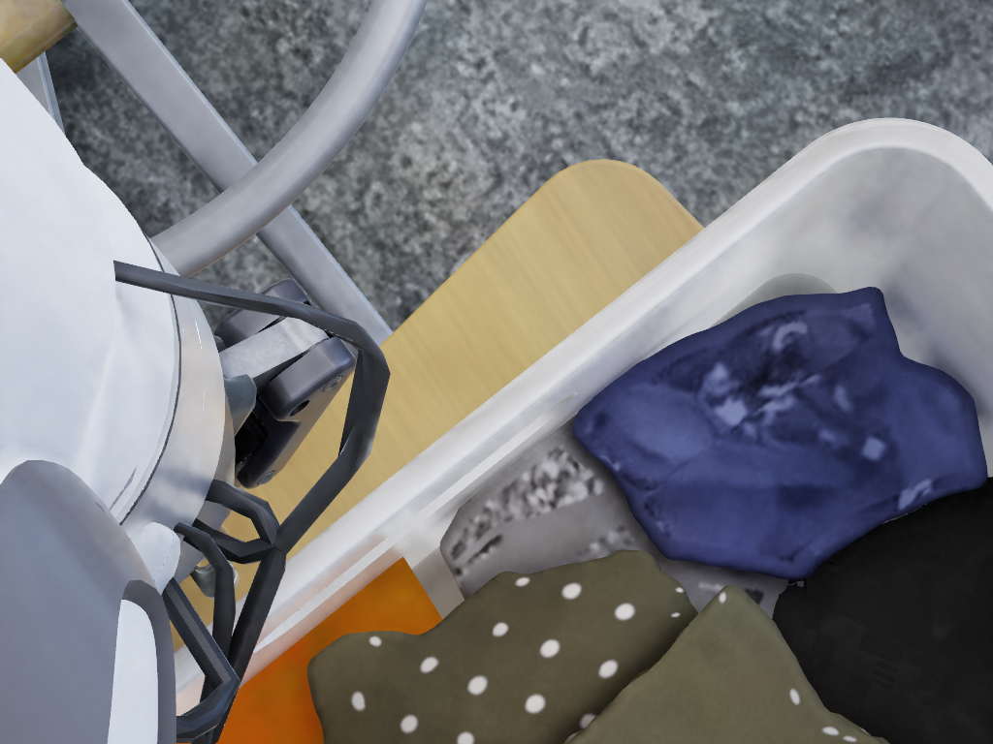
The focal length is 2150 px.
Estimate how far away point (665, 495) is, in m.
0.547
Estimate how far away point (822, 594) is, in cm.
55.4
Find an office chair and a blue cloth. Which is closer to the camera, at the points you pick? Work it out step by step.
Office chair: at (367, 69), depth ≈ 107.0 cm
Blue cloth: at (768, 456), depth ≈ 55.0 cm
Comparison: 55.0 < 107.0
Answer: blue cloth
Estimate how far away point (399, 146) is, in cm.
133.2
